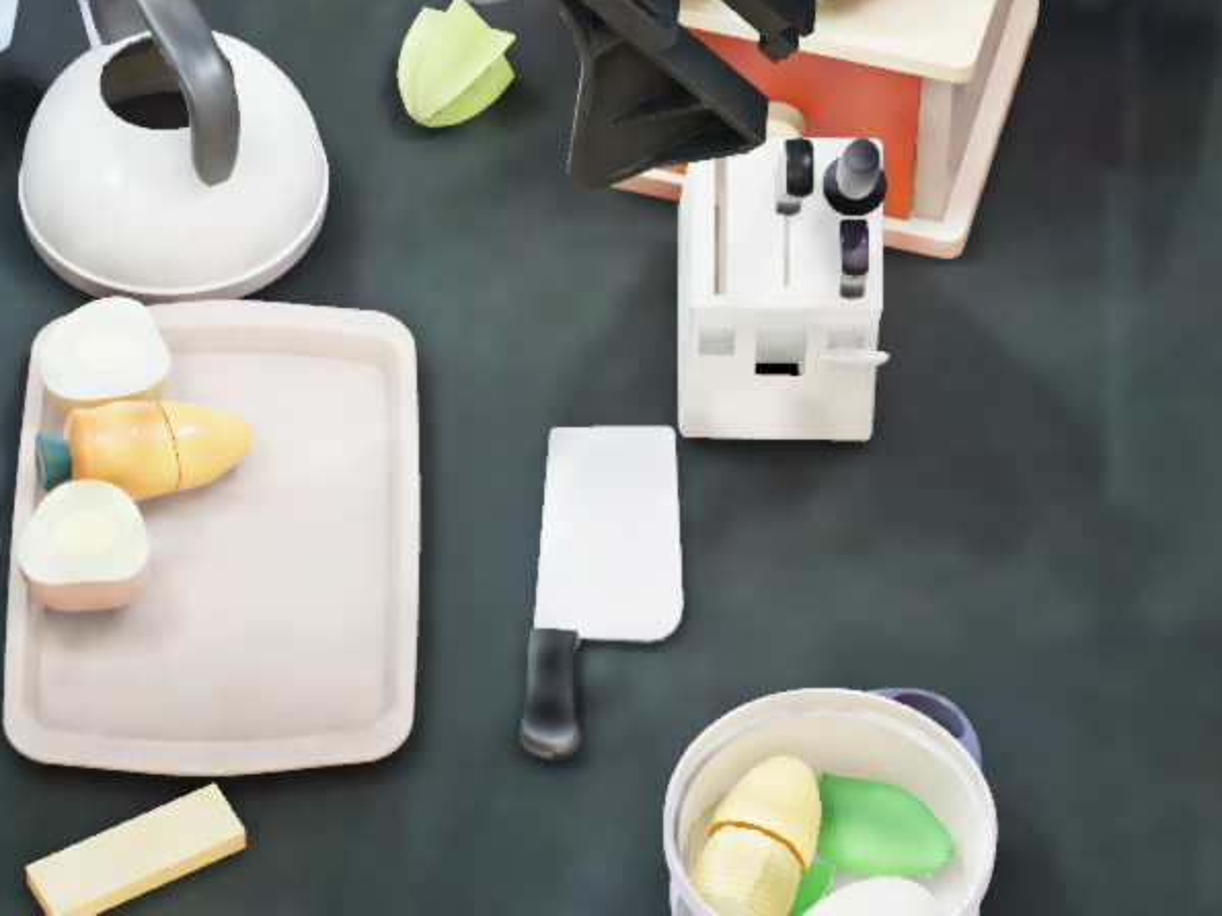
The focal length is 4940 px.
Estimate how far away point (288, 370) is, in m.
1.918
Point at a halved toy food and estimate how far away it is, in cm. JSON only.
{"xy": [68, 543], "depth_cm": 181.9}
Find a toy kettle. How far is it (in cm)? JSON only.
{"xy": [214, 148], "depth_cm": 189.3}
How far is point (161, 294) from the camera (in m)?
1.933
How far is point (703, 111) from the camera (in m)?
1.595
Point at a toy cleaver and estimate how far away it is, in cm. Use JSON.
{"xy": [635, 530], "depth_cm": 186.1}
